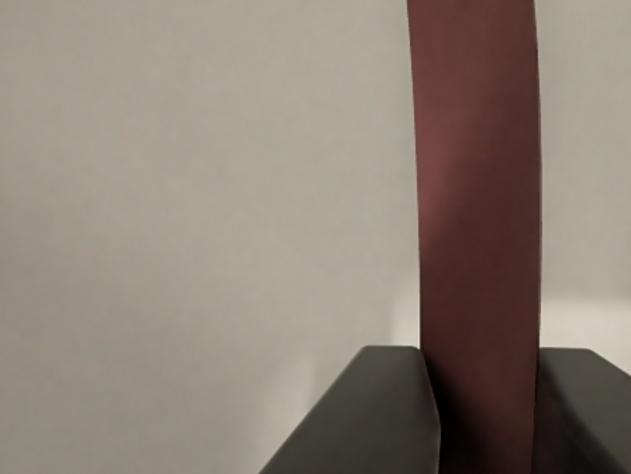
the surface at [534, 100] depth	3.9 inches
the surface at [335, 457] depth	3.5 inches
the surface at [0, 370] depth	6.8 inches
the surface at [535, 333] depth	4.1 inches
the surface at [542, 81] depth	6.3 inches
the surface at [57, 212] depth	6.5 inches
